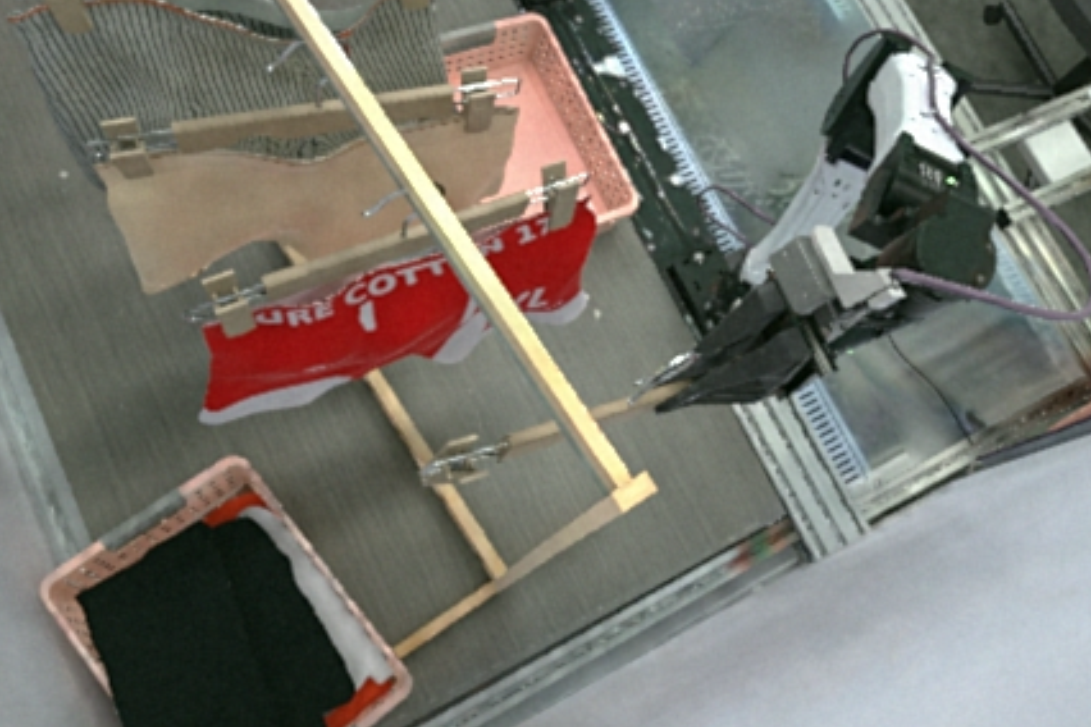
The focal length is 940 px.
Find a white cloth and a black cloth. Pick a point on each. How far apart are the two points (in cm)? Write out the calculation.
White cloth: at (321, 597), depth ~ 94.2 cm
Black cloth: at (244, 674), depth ~ 88.7 cm
Offset across the image ~ 7.8 cm
Depth offset = 94.2 - 88.7 = 5.5 cm
Straight-line distance = sqrt(offset across the image**2 + depth offset**2) = sqrt(7.8**2 + 5.5**2) = 9.5 cm
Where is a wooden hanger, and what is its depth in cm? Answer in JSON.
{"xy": [298, 280], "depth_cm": 61.4}
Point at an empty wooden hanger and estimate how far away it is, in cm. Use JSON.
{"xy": [454, 456], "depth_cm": 56.5}
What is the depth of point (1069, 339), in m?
1.391
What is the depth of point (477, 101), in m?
0.695
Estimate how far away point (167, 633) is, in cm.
88.0
